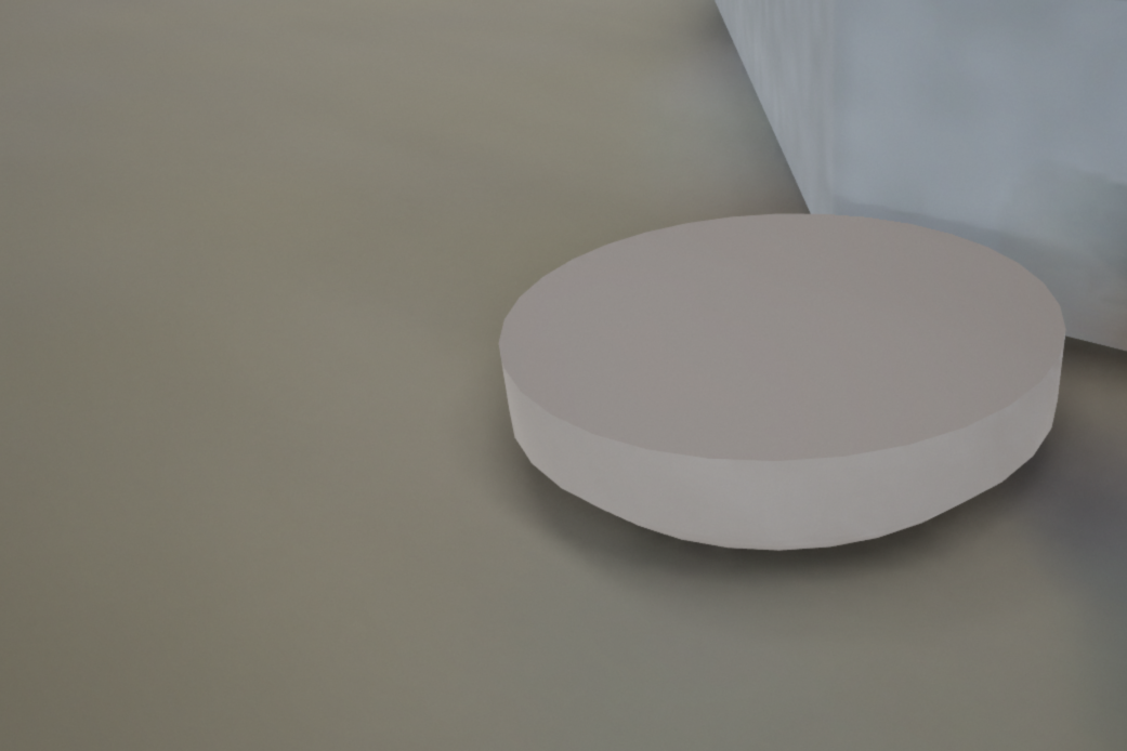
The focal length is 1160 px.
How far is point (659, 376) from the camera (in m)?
0.138
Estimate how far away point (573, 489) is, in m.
0.135
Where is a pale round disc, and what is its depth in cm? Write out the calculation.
Position in the image: (820, 369)
Endpoints: (504, 382), (1059, 382)
Span in pixels = 1059 - 504 = 555 px
True span: about 6.5 cm
Distance from the camera = focal length * true span / span in pixels = 1160 * 6.5 / 555 = 13.6 cm
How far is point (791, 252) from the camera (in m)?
0.168
